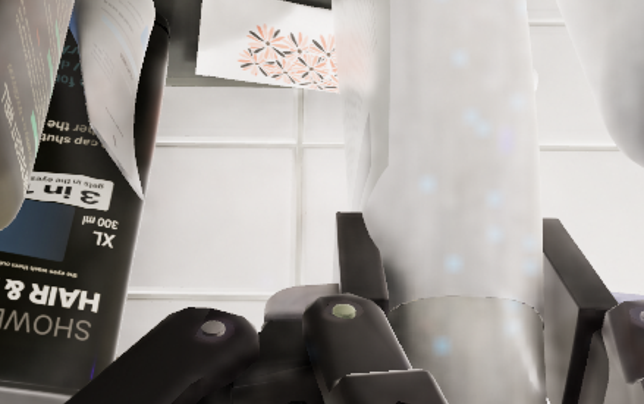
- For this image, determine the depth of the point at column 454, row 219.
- Estimated at 14.3 cm.
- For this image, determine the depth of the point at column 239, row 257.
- Estimated at 33.9 cm.
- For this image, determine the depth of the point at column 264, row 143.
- Estimated at 37.5 cm.
